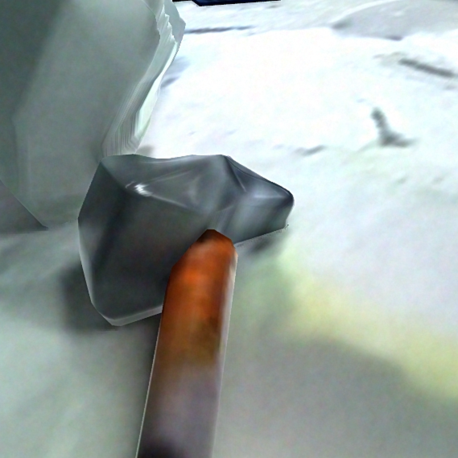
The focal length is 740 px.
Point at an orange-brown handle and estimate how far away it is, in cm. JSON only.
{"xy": [179, 419], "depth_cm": 29.8}
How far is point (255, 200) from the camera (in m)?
0.437
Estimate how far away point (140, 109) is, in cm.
55.5
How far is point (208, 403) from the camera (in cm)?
31.1
